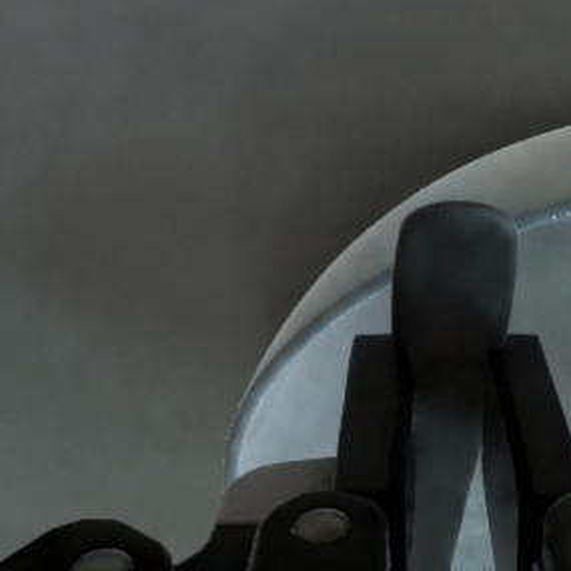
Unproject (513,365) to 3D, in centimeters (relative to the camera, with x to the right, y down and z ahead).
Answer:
(2.8, 1.0, 12.0)

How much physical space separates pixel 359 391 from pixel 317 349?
0.295ft

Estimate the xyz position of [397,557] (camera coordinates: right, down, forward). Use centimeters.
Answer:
(1.1, 2.7, 10.0)

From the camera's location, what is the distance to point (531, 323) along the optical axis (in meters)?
0.223

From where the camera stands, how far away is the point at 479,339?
4.87 inches

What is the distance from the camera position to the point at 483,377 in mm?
130

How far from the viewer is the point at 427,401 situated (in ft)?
0.442

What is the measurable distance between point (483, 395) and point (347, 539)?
5.0 centimetres

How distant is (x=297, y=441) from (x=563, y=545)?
13.9 centimetres

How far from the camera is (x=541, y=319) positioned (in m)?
0.221

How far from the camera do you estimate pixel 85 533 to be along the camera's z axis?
92 mm

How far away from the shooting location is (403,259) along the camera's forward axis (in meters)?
0.113

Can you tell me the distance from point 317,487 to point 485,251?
3.1 cm

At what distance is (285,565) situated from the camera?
0.086 m

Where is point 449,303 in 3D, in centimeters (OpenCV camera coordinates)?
(2.0, 0.2, 11.9)

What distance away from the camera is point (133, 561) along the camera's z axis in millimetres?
88
